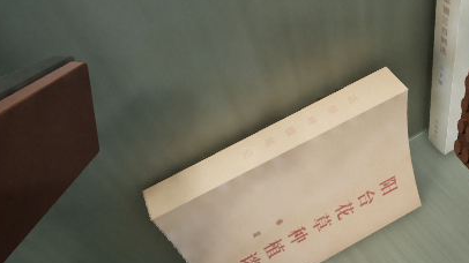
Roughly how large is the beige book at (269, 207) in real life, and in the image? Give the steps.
True size ~ 20.8 cm
Opposite edges: (181, 255), (407, 133)
Size in pixels = sqrt((407 - 181)**2 + (255 - 133)**2) = 257 px
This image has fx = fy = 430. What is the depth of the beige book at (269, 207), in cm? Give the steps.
Depth = focal length * true size / size in pixels = 430 * 20.8 / 257 = 34.8 cm
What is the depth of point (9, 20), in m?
0.20
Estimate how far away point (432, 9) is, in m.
0.34
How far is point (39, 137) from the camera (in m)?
0.07
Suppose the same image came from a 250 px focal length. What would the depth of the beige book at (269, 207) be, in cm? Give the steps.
Depth = focal length * true size / size in pixels = 250 * 20.8 / 257 = 20.2 cm
